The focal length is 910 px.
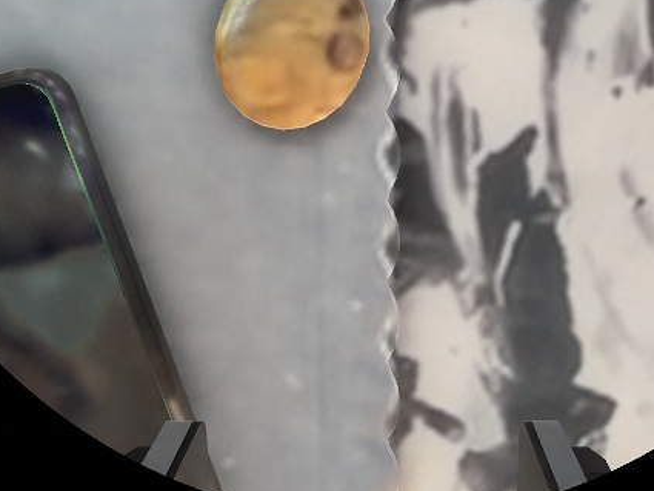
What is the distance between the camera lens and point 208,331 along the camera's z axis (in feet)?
0.840

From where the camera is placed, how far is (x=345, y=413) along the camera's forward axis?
0.851ft

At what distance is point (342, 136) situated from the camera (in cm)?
24.2

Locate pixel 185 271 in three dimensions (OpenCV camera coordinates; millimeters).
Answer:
(-39, 7, 252)

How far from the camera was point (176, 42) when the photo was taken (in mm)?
239

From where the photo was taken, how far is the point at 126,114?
0.244m

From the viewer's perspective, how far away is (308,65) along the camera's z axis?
0.739 feet

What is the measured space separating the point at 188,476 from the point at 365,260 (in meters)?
0.103

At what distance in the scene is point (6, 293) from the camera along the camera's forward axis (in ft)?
0.804

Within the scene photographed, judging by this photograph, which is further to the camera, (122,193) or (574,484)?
(122,193)

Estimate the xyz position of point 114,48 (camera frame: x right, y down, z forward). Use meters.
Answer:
(-0.055, -0.051, 0.240)

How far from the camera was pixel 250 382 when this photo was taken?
25.9cm

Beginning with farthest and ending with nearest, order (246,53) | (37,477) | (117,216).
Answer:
1. (117,216)
2. (246,53)
3. (37,477)

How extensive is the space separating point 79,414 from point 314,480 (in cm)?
6.9

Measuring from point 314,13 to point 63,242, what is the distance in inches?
3.46

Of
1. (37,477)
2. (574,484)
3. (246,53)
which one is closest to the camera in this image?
(37,477)

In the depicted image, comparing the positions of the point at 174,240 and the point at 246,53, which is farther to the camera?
the point at 174,240

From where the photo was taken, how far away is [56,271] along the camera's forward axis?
243mm

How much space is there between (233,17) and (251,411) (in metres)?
0.109

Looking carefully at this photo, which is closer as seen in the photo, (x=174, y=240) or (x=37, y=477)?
(x=37, y=477)

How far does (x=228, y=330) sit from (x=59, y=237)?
5.1 centimetres

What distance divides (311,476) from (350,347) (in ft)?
0.135

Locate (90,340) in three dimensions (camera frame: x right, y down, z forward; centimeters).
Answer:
(-6.3, 2.5, 24.7)
